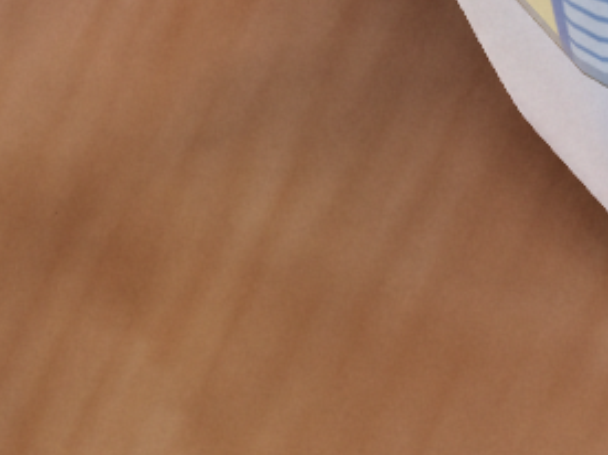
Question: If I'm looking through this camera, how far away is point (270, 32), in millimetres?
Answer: About 633 mm.

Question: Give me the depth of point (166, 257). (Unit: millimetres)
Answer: About 620 mm.

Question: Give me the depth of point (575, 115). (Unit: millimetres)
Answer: About 585 mm.

